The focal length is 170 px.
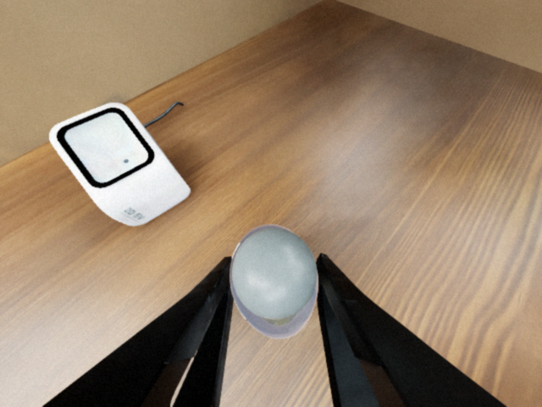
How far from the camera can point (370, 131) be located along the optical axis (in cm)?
31.4

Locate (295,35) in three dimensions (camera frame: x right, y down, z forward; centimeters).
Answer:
(6.3, -44.2, 45.6)

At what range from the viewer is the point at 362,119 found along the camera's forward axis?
32.7cm

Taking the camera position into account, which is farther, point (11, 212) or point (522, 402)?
point (11, 212)

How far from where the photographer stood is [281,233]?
0.06 metres

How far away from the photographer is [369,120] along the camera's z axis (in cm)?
32.5

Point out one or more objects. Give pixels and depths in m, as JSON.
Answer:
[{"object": "white wedge-shaped gadget", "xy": [138, 161], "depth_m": 0.236}]

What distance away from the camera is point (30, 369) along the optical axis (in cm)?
17.5

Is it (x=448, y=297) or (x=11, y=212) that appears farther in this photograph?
(x=11, y=212)

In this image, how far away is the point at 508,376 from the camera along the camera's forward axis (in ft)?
0.57

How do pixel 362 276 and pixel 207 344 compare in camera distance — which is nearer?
pixel 207 344

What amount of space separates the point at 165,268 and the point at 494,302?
1.291ft

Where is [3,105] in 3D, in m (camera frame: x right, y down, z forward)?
(-0.384, -0.141, 0.249)

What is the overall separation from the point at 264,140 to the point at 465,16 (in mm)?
584

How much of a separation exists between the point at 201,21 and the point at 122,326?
53.8 centimetres

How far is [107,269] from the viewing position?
0.704 feet

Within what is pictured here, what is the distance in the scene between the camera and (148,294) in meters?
0.20

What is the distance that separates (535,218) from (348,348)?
387 mm
